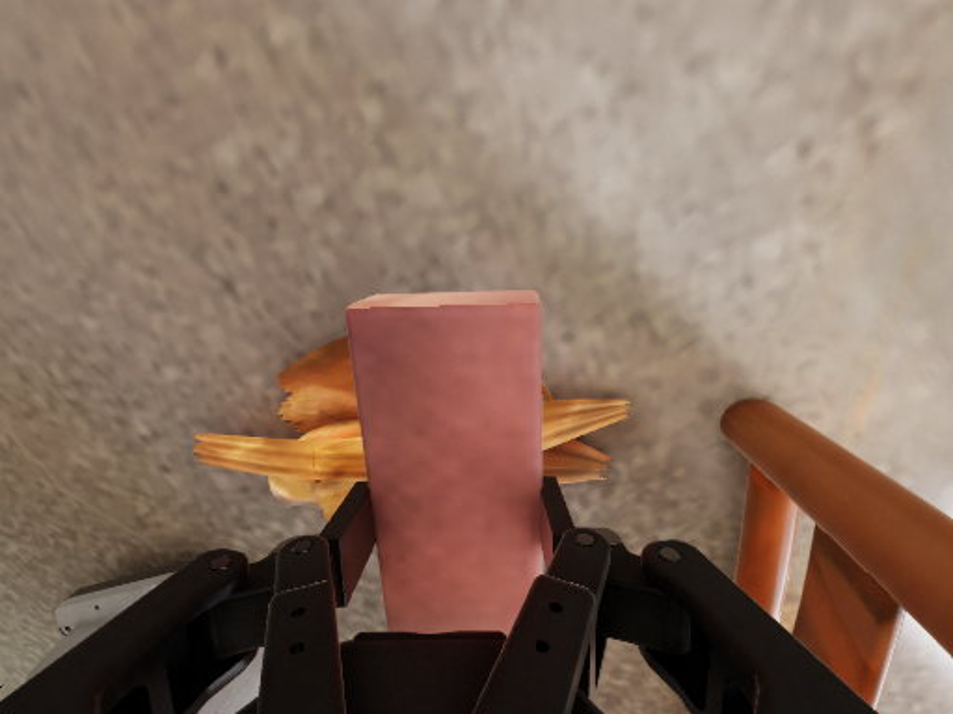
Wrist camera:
### Work out how far left or right the long golden husk at [263, 462] is from the claw. Use centimeters. A rough figure will do. Count left as positive.
14

